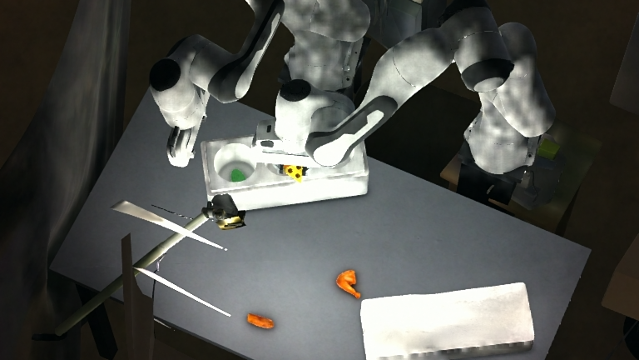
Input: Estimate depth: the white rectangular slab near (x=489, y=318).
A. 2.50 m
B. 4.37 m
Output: B. 4.37 m
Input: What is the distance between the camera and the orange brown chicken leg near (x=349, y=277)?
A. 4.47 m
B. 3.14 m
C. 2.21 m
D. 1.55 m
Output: A. 4.47 m
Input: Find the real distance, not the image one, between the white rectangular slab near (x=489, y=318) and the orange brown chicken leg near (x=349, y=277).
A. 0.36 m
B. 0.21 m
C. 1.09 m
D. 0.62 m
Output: A. 0.36 m
